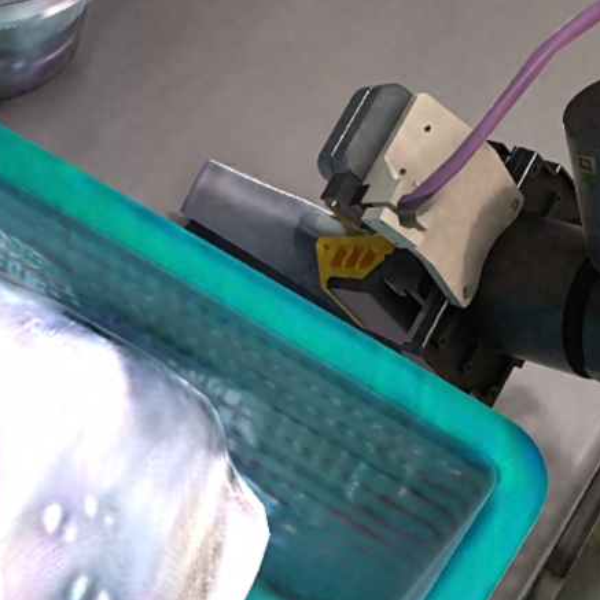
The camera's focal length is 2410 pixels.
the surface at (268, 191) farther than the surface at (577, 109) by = 6.8 in
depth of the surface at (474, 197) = 36.4 in
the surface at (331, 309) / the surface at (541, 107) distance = 6.3 in
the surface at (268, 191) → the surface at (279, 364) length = 6.2 in
